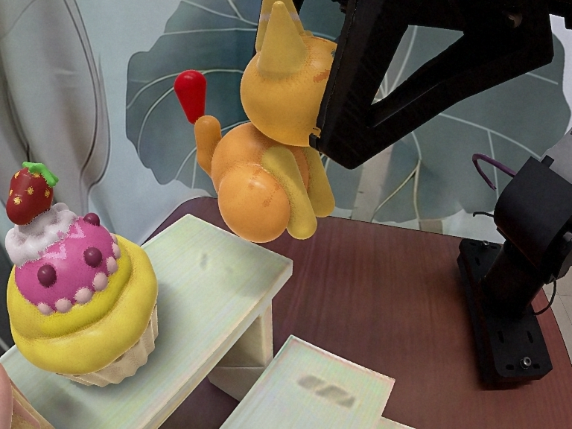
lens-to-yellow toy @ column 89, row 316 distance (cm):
6
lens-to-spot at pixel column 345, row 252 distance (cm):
38
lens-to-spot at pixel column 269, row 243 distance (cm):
39
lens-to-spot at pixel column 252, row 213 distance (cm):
7
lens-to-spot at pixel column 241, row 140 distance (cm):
8
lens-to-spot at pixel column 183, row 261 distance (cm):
12
